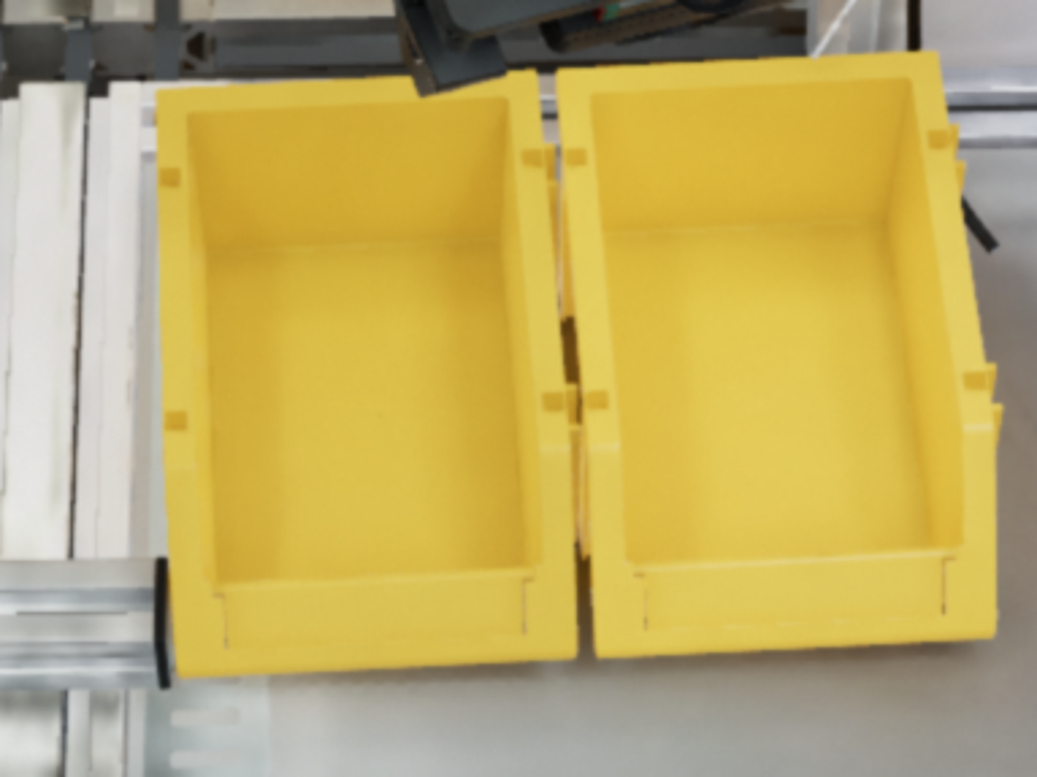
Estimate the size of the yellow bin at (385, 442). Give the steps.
True size ≈ 18.7 cm
Edge pixels: (353, 78), (383, 668)
Size in pixels = √((383 - 353)² + (668 - 78)²) = 591 px
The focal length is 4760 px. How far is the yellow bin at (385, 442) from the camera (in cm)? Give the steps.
Distance = focal length · true size / size in pixels = 4760 · 18.7 / 591 = 150.6 cm
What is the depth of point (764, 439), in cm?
149.0
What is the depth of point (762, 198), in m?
1.528
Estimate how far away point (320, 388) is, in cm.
150.6
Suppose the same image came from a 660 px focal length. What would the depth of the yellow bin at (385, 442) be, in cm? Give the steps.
Distance = focal length · true size / size in pixels = 660 · 18.7 / 591 = 20.9 cm
